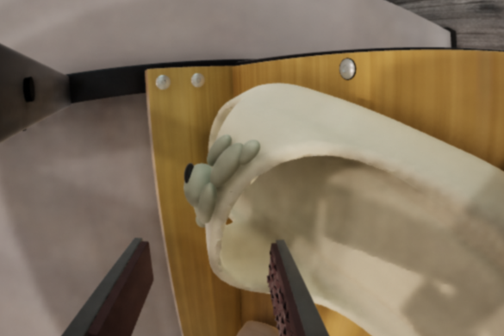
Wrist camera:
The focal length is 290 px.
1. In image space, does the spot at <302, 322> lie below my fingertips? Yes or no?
Yes.
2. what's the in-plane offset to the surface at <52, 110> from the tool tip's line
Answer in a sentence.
The in-plane displacement between the gripper axis and the surface at <52, 110> amounts to 3.2 inches left and 2.5 inches up.
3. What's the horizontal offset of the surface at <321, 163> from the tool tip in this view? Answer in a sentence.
I need to move sideways to line up with the surface at <321, 163>, and the move is 2.0 inches right.
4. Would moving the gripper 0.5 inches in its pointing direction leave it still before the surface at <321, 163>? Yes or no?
Yes.
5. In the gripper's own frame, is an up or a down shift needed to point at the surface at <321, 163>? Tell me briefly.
Move the gripper up.
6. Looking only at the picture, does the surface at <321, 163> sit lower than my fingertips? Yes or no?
No.
